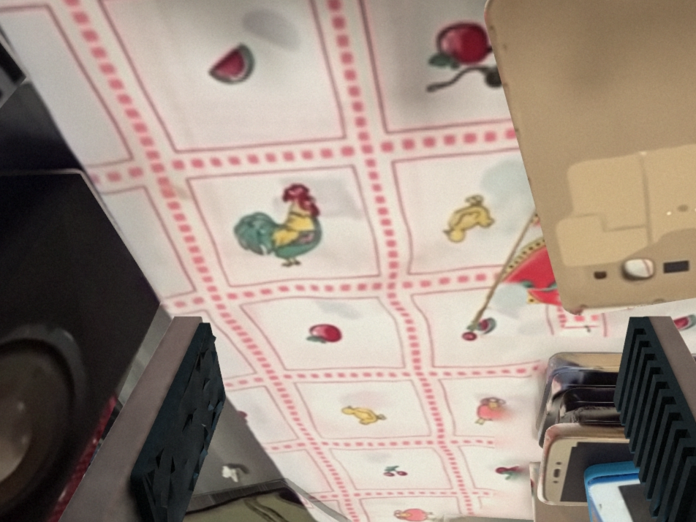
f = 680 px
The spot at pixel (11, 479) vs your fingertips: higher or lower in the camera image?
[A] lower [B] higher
[A] lower

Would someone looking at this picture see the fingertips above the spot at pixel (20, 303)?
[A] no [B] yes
[A] no

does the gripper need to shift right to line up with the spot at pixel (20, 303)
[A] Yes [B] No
[B] No

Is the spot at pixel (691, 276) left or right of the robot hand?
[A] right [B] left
[A] right

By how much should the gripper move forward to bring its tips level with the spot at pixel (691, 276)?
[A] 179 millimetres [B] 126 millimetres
[B] 126 millimetres

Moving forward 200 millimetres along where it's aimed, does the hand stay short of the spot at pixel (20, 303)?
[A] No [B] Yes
[A] No

